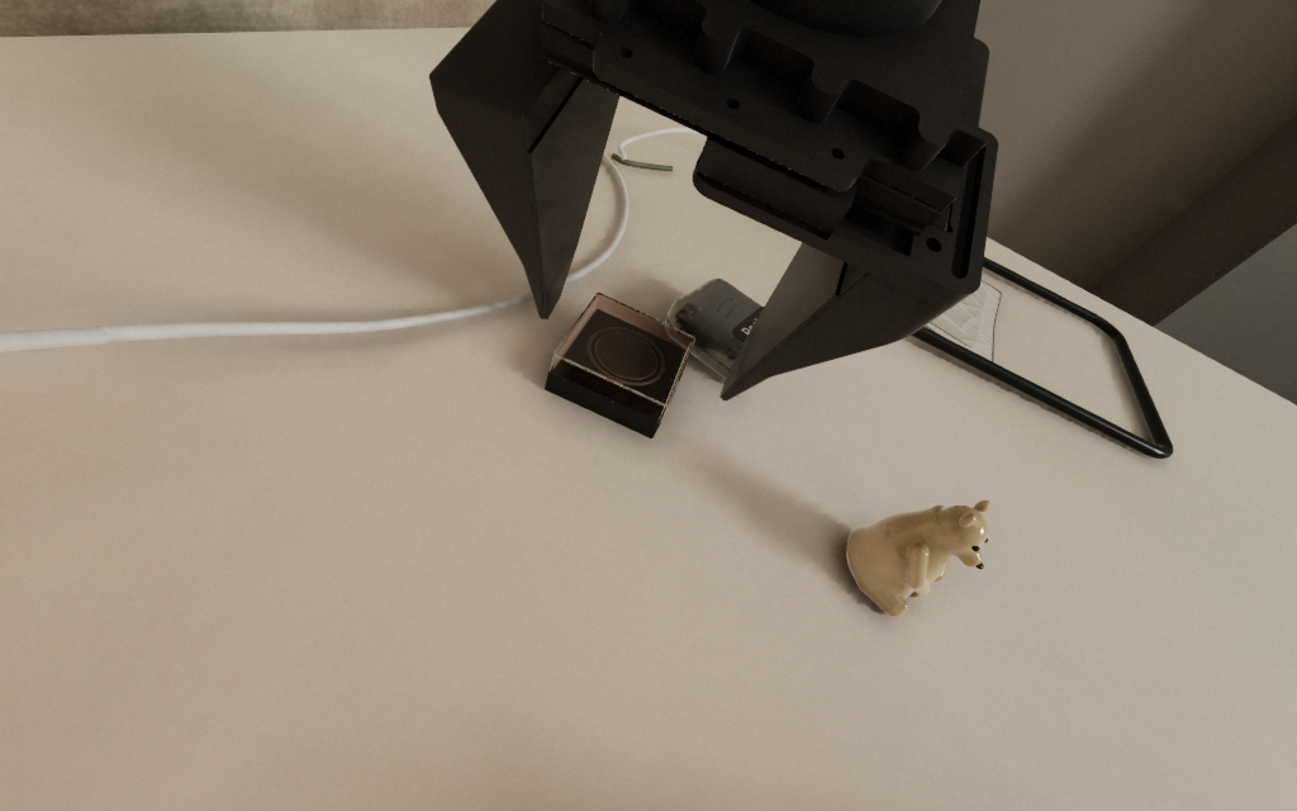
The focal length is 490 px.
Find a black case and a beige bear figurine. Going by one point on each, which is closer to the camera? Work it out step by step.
Black case: at (620, 338), depth ≈ 17.1 cm
Beige bear figurine: at (891, 575), depth ≈ 14.4 cm
Depths: 14.4 < 17.1
Answer: beige bear figurine
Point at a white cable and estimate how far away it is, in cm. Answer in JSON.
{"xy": [118, 335], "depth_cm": 9.8}
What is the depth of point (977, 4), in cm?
9.9
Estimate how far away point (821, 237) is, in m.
0.10
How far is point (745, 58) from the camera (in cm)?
8.6
